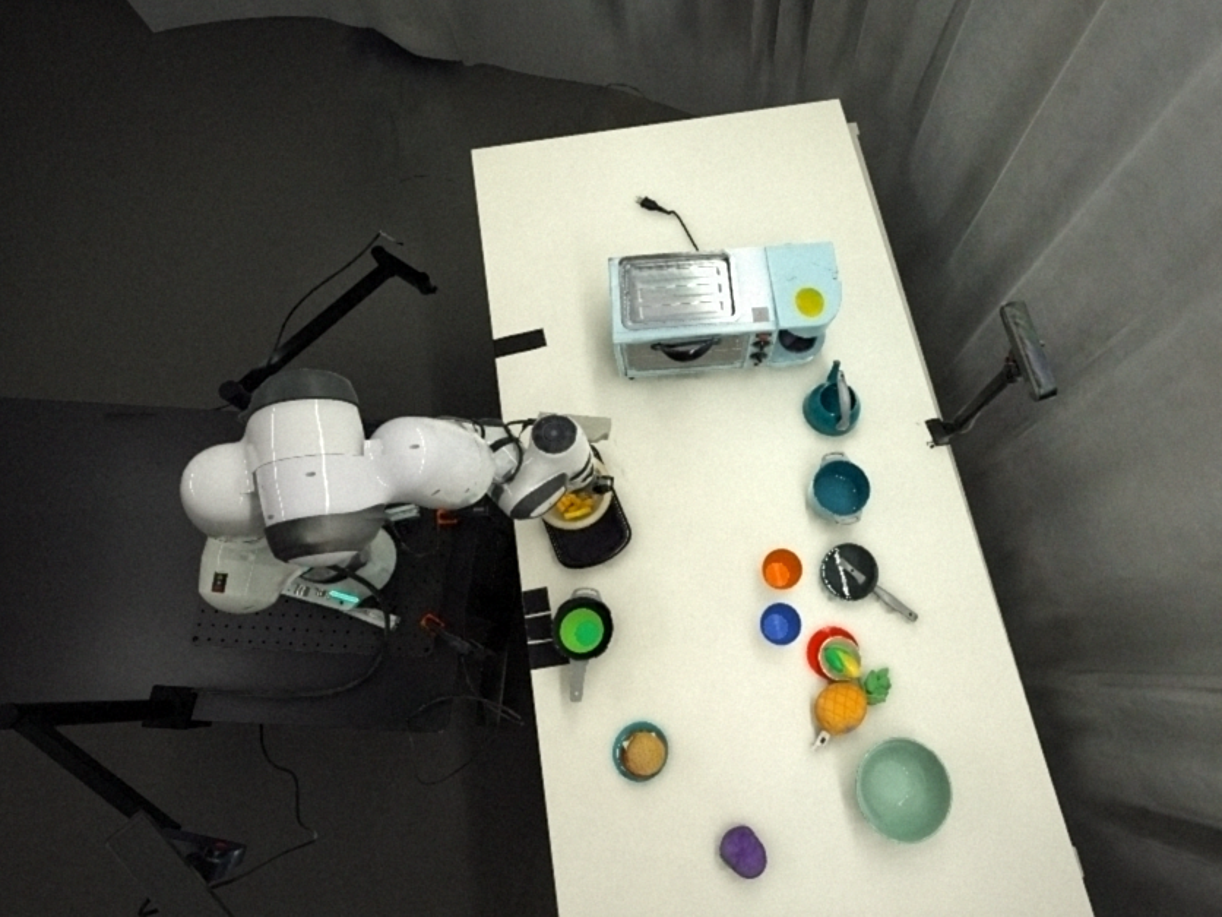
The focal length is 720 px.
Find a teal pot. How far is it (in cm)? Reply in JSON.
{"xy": [835, 480], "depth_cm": 149.9}
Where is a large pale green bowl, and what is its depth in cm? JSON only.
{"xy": [905, 793], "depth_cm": 131.7}
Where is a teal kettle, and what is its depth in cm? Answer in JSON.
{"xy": [830, 410], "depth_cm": 154.7}
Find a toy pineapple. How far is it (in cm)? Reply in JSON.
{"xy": [838, 711], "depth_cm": 128.7}
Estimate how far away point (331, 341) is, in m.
2.42
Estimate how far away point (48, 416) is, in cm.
148.1
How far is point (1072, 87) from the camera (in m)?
1.23
